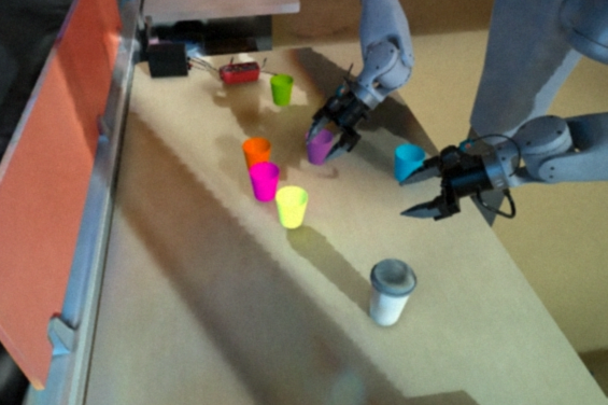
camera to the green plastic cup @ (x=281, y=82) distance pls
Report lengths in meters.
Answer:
1.56 meters
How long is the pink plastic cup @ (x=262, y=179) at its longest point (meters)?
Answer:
0.10 meters
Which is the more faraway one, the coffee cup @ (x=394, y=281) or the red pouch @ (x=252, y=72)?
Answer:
The red pouch
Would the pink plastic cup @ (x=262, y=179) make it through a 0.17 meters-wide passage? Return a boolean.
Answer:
True
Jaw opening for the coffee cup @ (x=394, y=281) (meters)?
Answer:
0.08 meters
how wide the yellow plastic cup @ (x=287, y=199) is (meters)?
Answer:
0.06 meters
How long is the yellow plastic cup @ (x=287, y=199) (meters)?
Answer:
0.10 meters
